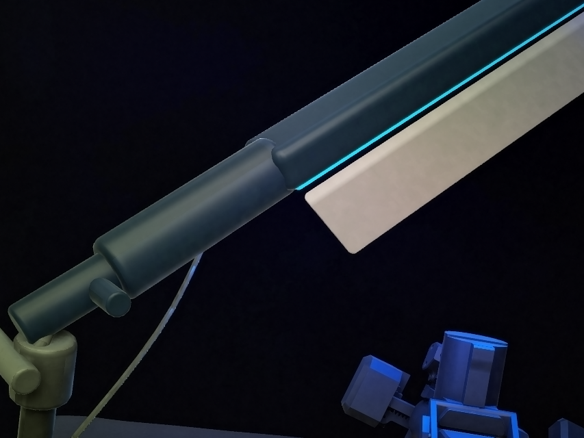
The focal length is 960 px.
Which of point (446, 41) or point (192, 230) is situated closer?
point (192, 230)

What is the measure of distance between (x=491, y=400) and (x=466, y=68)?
1.020ft

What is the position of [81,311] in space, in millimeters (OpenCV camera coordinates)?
(-127, 55, 578)

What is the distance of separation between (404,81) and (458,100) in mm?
51

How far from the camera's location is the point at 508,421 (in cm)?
82.4

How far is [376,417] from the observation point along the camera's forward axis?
943 mm

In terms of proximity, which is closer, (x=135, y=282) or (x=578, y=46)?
(x=135, y=282)

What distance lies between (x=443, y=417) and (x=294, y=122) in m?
0.313

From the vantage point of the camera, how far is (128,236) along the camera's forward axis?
1.929ft

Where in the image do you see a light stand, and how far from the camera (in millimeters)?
[436, 73], 677 millimeters

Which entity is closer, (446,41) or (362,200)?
(362,200)

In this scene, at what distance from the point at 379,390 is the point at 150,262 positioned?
1.379 feet

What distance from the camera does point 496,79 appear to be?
2.312 feet

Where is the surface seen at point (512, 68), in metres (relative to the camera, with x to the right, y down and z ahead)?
(0.164, -0.112, 0.712)

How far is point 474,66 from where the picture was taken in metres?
0.696

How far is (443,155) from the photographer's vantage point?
668mm

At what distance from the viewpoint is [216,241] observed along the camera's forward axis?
617 mm

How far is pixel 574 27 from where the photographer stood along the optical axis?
2.426ft
